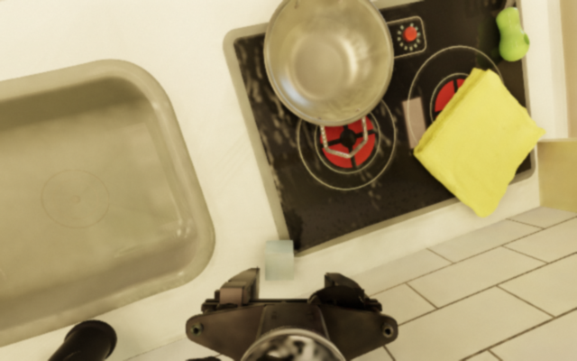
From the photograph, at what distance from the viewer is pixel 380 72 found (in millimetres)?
202

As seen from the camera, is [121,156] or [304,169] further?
[121,156]

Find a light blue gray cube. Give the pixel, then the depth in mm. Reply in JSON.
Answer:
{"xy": [279, 260], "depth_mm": 202}

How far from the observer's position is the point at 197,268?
0.212 meters

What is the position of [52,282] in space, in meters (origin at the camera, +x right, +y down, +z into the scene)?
(-0.226, 0.097, 0.246)

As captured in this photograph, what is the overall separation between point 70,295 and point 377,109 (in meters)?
0.309

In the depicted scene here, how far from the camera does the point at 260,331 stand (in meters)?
0.098

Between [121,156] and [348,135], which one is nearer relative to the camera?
[348,135]

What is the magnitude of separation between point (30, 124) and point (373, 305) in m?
0.305

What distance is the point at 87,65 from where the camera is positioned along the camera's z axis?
0.591 feet

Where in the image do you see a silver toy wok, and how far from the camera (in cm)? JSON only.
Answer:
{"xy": [321, 39], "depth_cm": 20.9}

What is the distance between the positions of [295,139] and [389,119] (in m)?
0.089

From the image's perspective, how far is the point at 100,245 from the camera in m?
0.261

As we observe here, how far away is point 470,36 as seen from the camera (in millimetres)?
235

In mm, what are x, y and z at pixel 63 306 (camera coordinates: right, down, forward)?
(-180, 101, 205)

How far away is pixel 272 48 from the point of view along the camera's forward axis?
18.7 cm

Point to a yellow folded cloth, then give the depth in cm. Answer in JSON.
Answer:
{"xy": [494, 121], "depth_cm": 24.2}

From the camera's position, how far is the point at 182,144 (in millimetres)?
199

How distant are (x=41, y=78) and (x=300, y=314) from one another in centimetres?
22.6

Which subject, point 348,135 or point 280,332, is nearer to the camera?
point 280,332
